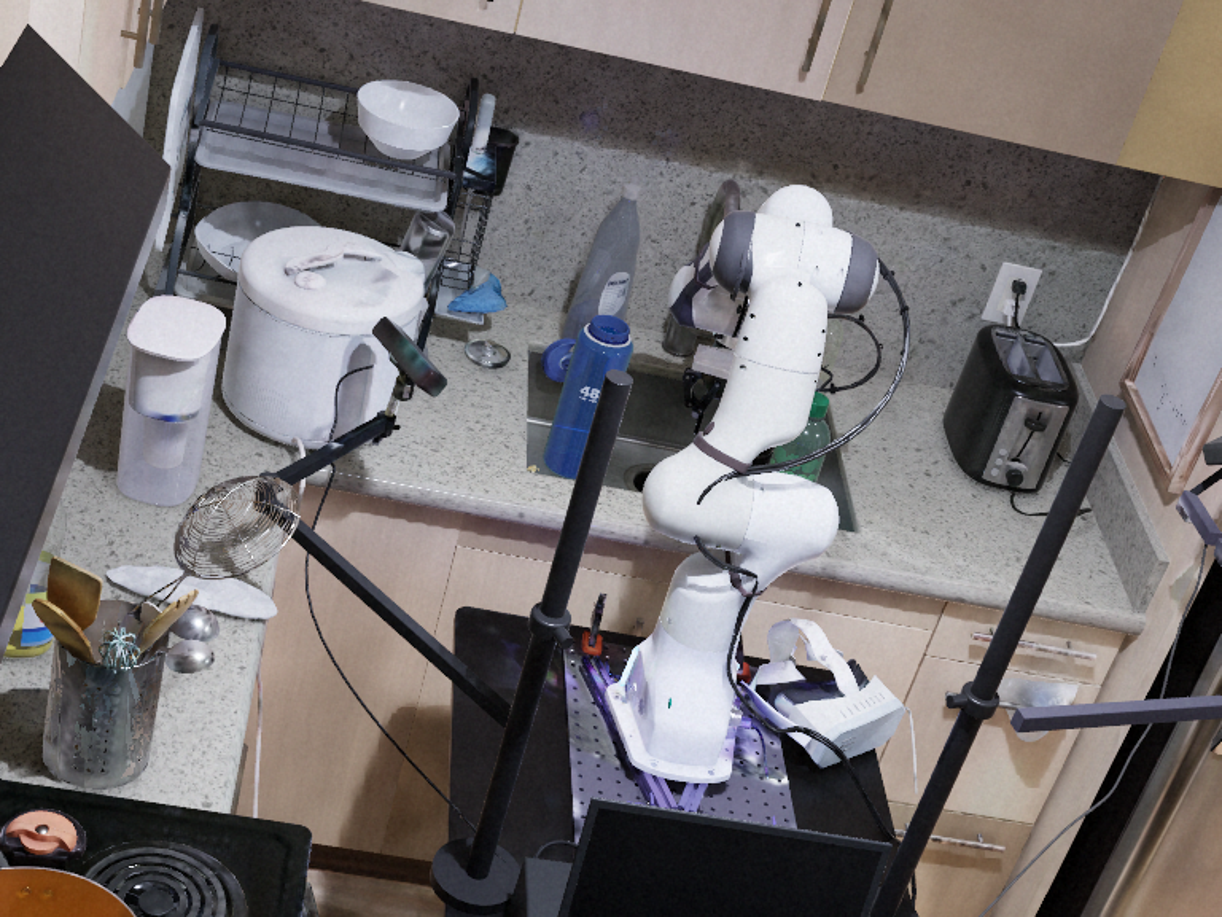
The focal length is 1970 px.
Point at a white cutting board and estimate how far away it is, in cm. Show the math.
Location: (185, 75)
Edge pixels: (161, 251), (190, 25)
Size in pixels = √((190 - 161)² + (251 - 25)²) = 228 px
Physical size ≈ 33.8 cm
Distance = focal length × physical size / size in pixels = 1970 × 33.8 / 228 = 292.0 cm
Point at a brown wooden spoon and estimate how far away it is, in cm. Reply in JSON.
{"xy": [81, 650], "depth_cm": 209.3}
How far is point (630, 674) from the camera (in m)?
2.662
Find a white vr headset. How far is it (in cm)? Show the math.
Location: (856, 714)
Edge pixels: (768, 650), (876, 746)
Size in pixels = √((876 - 768)² + (746 - 650)²) = 144 px
Physical size ≈ 20.8 cm
Distance = focal length × physical size / size in pixels = 1970 × 20.8 / 144 = 284.6 cm
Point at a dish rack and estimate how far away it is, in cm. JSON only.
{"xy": [221, 142], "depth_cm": 302.3}
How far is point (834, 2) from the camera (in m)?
2.780
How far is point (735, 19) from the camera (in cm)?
279.0
